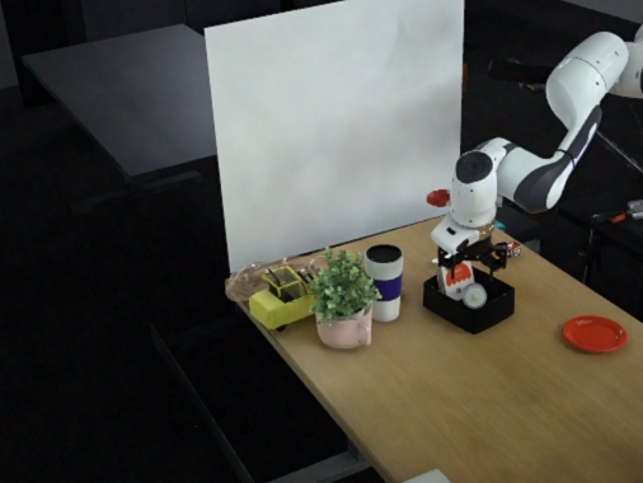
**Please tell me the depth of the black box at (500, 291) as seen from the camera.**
7.1 feet

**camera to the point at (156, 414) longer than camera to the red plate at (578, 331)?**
Yes

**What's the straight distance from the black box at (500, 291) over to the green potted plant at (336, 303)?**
1.4 feet

